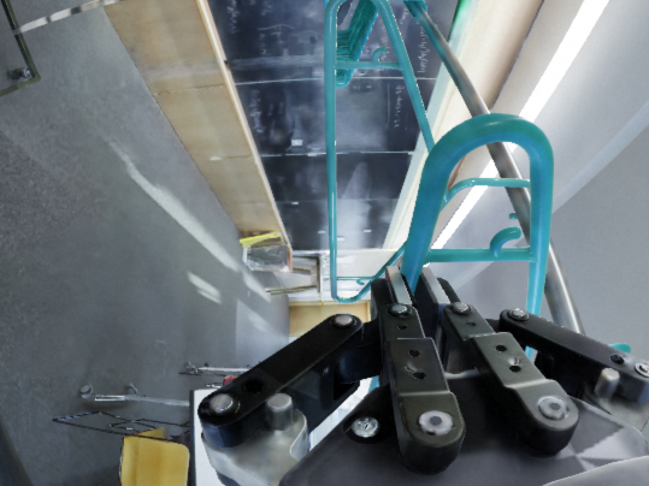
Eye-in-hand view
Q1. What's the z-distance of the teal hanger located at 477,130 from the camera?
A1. approximately 10.0 centimetres

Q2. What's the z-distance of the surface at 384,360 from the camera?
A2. approximately 10.1 centimetres

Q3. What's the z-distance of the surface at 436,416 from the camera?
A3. approximately 6.3 centimetres

